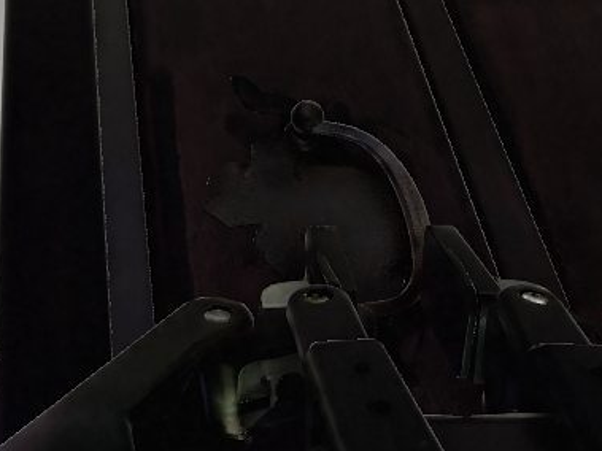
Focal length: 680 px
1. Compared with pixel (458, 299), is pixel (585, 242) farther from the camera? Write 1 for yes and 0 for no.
1
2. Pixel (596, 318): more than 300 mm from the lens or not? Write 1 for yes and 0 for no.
0
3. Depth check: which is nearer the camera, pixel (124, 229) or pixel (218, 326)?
pixel (218, 326)
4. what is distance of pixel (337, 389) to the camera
roughly 93 mm
